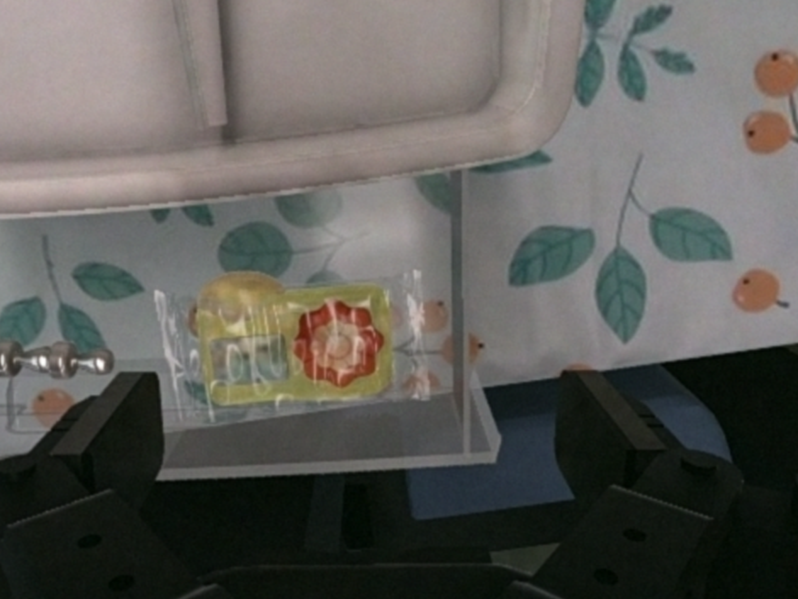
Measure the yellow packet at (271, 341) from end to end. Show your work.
Physical span ≈ 7.3 cm
Endpoints: (163, 349), (425, 331)
Apparent span = √((425 - 163)² + (349 - 331)²) = 263 px
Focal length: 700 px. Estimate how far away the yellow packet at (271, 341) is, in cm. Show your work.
Depth = focal length · physical span / apparent span = 700 · 7.3 / 263 = 19.4 cm
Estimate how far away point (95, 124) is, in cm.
13.7
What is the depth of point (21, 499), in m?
0.094
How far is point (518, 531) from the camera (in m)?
1.088
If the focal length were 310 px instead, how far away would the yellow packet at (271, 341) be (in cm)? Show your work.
Depth = focal length · physical span / apparent span = 310 · 7.3 / 263 = 8.6 cm
